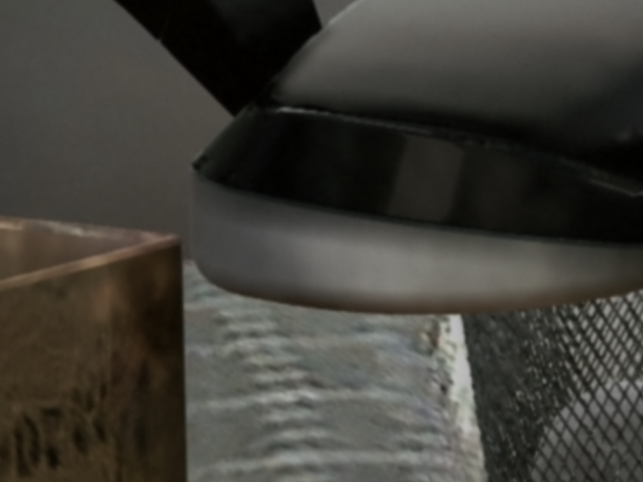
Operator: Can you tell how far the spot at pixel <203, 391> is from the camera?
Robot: 2.167 meters
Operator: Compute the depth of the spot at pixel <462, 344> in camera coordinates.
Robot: 2.314 meters
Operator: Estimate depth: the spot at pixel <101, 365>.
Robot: 0.701 meters
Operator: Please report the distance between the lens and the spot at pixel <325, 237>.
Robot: 0.493 meters
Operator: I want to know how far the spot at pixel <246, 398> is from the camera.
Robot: 2.174 meters
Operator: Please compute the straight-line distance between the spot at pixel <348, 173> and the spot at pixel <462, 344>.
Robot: 1.825 meters
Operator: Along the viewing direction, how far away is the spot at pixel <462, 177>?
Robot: 0.488 meters
